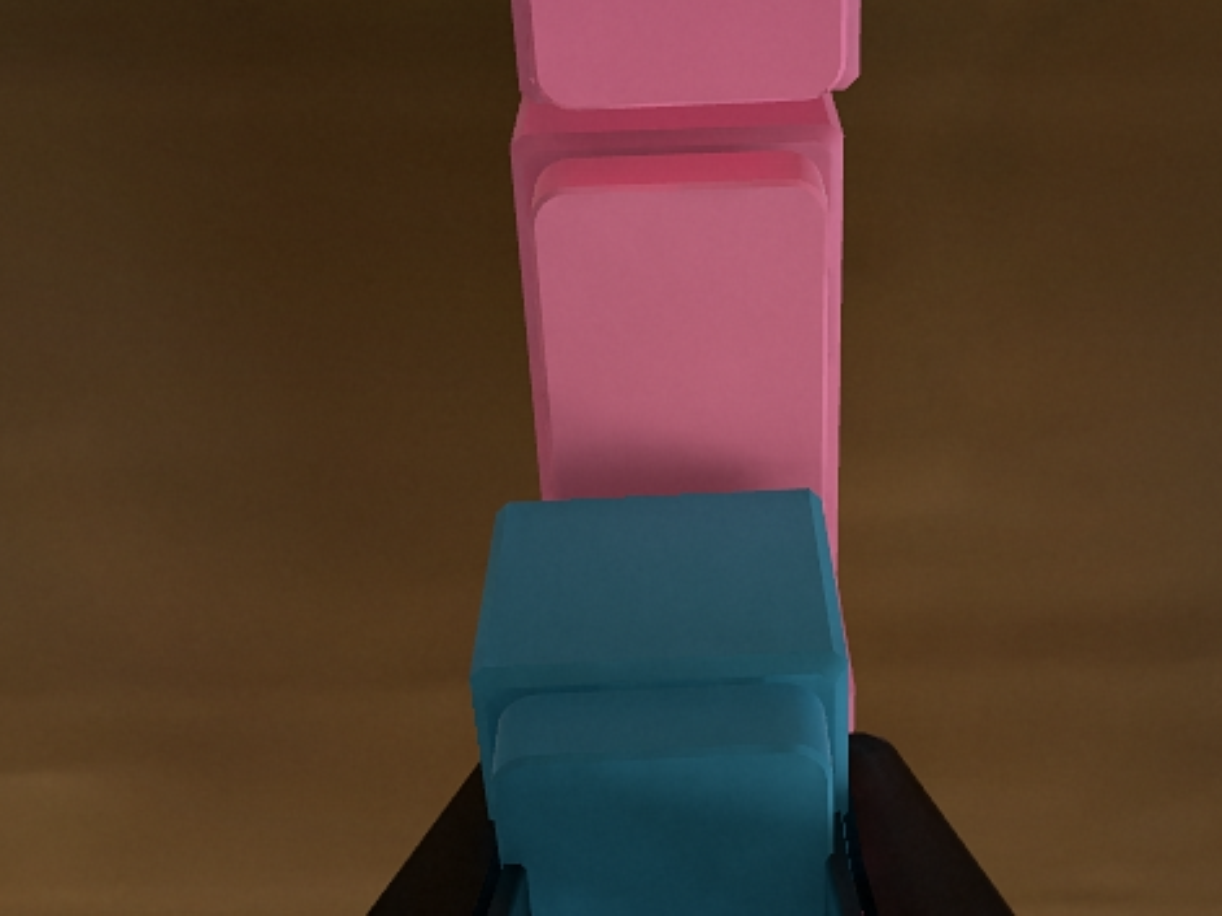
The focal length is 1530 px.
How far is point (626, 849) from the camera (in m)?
0.079
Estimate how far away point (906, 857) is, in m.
0.079
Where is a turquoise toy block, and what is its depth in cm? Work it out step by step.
Location: (701, 668)
Endpoints: (472, 701), (848, 701)
Apparent size = 848 - 472 = 376 px
Physical size ≈ 2.0 cm
Distance = focal length * physical size / apparent size = 1530 * 2.0 / 376 = 8.1 cm
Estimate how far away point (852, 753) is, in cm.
9.2
